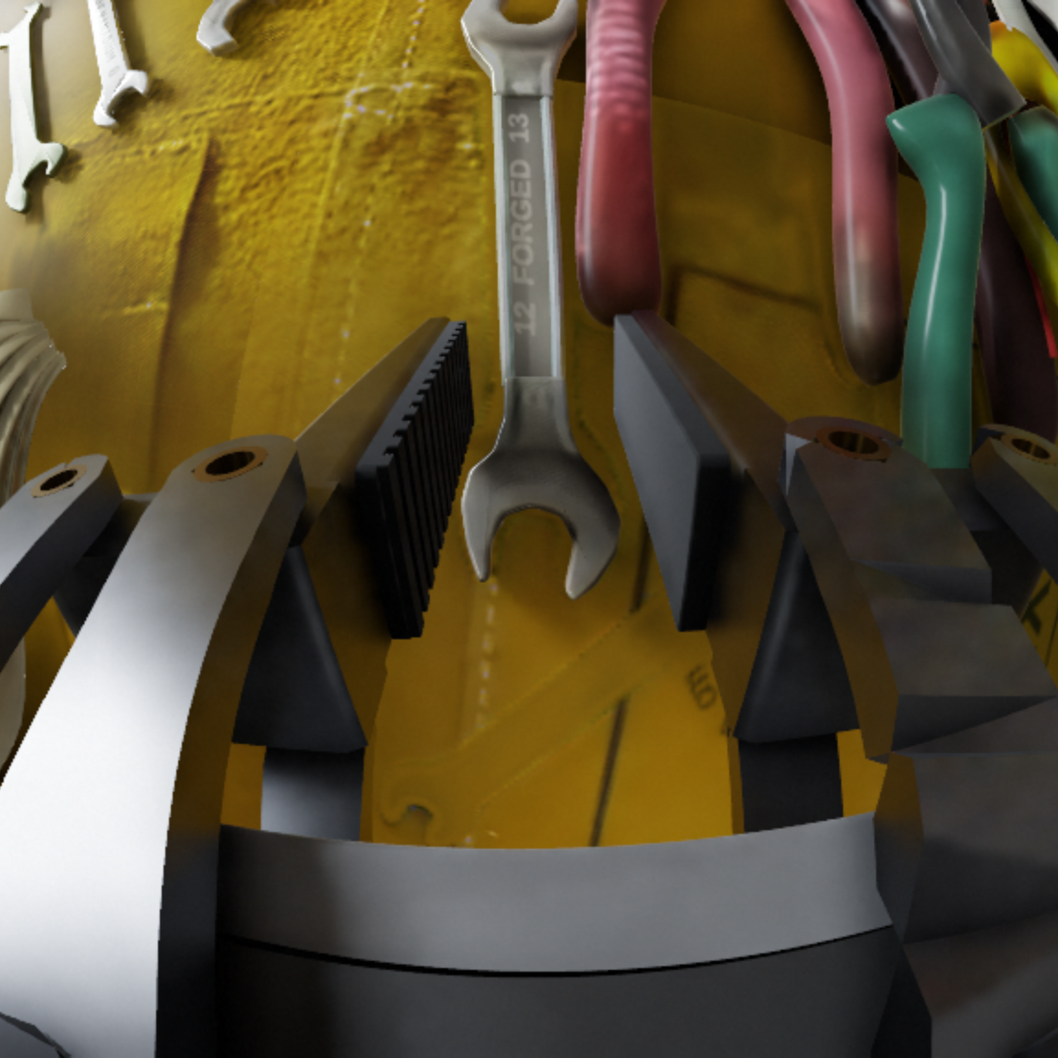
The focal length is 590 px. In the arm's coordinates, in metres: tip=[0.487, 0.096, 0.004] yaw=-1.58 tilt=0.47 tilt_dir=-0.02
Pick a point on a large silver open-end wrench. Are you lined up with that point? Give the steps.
Large silver open-end wrench: at (531, 318)
Where the gripper would land: (542, 373)
Error right in the picture ≈ -0.002 m
Error up in the picture ≈ 0.011 m
Picture right, in the arm's axes = (cos(yaw), sin(yaw)) = (cos(-1.58), sin(-1.58)) = (-0.009, -1.000)
Picture up, in the arm's axes = (-sin(yaw), cos(yaw)) = (1.000, -0.009)
Move = error right × picture right + error up × picture up = -0.002 × (-0.009, -1.000) + 0.011 × (1.000, -0.009) = (0.011, 0.002) m
Target = tip + move = (0.487, 0.096) + (0.011, 0.002) = (0.498, 0.098) m
Distance to move = √(0.011² + 0.002²) = 0.011 m
Lined up (within 0.02 m)? 0.011 < 0.02, so yes
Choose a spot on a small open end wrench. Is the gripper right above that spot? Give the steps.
Small open end wrench: at (24, 169)
Where the gripper would land: (542, 373)
Error right in the picture ≈ -0.154 m
Error up in the picture ≈ 0.084 m
Picture right, in the arm's axes = (cos(yaw), sin(yaw)) = (cos(-1.58), sin(-1.58)) = (-0.009, -1.000)
Picture up, in the arm's axes = (-sin(yaw), cos(yaw)) = (1.000, -0.009)
Move = error right × picture right + error up × picture up = -0.154 × (-0.009, -1.000) + 0.084 × (1.000, -0.009) = (0.085, 0.153) m
Target = tip + move = (0.487, 0.096) + (0.085, 0.153) = (0.572, 0.249) m
Distance to move = √(0.085² + 0.153²) = 0.175 m
Lined up (within 0.02 m)? 0.175 ≥ 0.02, so no
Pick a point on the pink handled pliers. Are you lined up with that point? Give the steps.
Pink handled pliers: at (875, 157)
Where the gripper would land: (542, 373)
Error right in the picture ≈ 0.074 m
Error up in the picture ≈ 0.049 m
Picture right, in the arm's axes = (cos(yaw), sin(yaw)) = (cos(-1.58), sin(-1.58)) = (-0.009, -1.000)
Picture up, in the arm's axes = (-sin(yaw), cos(yaw)) = (1.000, -0.009)
Move = error right × picture right + error up × picture up = 0.074 × (-0.009, -1.000) + 0.049 × (1.000, -0.009) = (0.048, -0.074) m
Target = tip + move = (0.487, 0.096) + (0.048, -0.074) = (0.535, 0.022) m
Distance to move = √(0.048² + (-0.074)²) = 0.088 m
Lined up (within 0.02 m)? 0.088 ≥ 0.02, so no
